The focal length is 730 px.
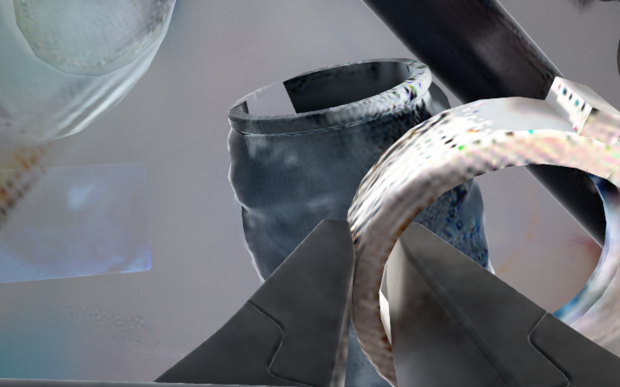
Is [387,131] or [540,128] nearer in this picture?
[540,128]

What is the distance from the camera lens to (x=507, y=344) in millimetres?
70

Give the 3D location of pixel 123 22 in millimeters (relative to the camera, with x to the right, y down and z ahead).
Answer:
(-35, -32, 137)

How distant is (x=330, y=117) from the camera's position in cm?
14.0

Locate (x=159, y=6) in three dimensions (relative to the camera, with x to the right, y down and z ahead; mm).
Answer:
(-29, -37, 142)

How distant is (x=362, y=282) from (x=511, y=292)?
2.4 cm

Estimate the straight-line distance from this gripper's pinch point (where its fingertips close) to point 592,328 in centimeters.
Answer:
4.0

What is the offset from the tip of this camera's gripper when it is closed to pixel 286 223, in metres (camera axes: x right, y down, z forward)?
(-0.013, -0.003, 0.037)

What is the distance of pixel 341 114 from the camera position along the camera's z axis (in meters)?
0.14

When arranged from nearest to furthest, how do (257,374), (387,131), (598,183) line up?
(257,374)
(598,183)
(387,131)

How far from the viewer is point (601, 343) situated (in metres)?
0.11

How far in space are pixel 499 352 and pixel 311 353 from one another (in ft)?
0.06

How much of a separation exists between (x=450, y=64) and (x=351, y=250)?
71 millimetres

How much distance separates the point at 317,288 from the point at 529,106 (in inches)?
1.70

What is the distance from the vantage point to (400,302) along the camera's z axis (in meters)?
0.10

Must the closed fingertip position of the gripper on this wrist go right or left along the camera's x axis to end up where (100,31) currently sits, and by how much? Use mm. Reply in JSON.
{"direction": "left", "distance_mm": 47}

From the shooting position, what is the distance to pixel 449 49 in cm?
15.1

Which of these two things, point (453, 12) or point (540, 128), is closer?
point (540, 128)

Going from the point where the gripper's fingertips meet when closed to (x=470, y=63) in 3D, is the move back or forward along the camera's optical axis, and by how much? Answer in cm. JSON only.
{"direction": "forward", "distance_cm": 3.8}

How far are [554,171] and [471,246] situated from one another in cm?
2.7

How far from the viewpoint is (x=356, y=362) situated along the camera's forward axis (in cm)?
16.2

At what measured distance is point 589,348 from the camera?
0.230ft

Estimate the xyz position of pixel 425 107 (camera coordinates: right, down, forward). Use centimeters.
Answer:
(2.3, -1.7, 14.5)

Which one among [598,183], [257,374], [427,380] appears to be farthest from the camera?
[598,183]

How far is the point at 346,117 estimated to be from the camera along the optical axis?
0.460 feet

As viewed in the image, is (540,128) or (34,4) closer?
(540,128)
